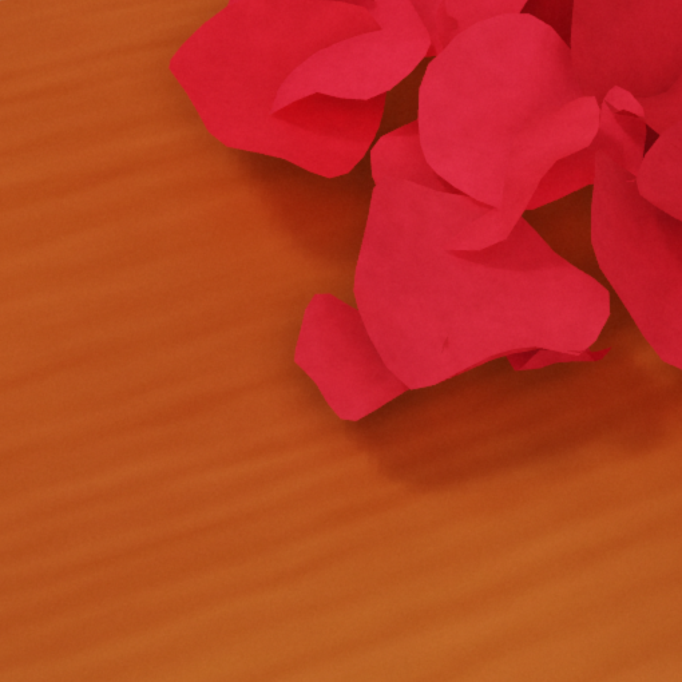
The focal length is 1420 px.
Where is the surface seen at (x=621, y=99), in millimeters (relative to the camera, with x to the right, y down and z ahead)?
(49, -43, 250)

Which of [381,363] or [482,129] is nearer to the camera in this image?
[381,363]

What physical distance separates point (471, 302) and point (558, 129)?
3.7 cm

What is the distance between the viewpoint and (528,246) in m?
0.231

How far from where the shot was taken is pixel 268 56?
10.10 inches

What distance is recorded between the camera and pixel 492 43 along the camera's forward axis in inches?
9.83

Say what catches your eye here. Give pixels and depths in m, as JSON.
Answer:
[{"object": "red petal", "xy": [417, 219], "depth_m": 0.229}]

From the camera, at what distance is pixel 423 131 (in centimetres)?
24.5

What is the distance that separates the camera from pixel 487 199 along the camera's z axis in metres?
0.233

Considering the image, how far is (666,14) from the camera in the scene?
257mm

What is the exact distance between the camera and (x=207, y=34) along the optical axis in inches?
10.14

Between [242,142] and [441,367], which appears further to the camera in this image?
[242,142]

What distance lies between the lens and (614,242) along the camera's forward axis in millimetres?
223

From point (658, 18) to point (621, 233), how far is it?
0.177 feet

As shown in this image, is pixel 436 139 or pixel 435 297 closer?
pixel 435 297

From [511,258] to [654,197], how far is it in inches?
0.97

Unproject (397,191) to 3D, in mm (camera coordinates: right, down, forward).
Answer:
(9, -24, 230)

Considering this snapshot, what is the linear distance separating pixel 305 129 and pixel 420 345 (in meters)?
0.054
